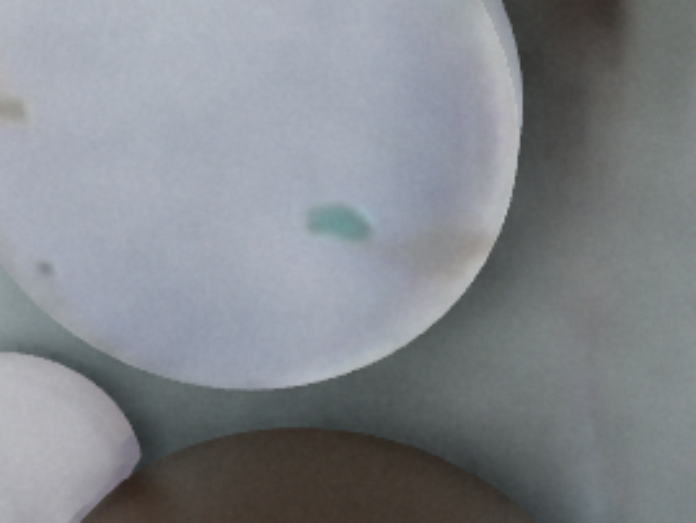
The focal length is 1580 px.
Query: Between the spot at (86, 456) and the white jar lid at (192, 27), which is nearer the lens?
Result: the white jar lid at (192, 27)
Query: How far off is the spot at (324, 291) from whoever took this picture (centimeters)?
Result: 19.4 cm
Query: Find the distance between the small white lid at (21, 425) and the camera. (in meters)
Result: 0.220 m
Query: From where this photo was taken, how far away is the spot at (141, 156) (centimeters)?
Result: 19.0 cm
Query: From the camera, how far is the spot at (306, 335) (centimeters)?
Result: 19.7 cm
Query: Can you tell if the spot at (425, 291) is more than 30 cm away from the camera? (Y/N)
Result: N
